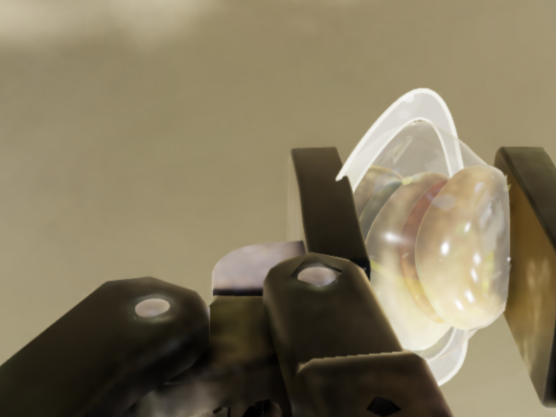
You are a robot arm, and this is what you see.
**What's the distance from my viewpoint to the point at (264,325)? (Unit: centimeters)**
12.7 centimeters

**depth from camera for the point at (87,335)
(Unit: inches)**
4.5 inches

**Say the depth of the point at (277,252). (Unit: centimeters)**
14.1 centimeters

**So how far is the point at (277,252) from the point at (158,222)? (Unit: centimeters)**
13.3 centimeters

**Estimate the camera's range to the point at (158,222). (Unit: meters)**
0.271 meters

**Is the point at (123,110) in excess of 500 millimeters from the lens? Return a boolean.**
false

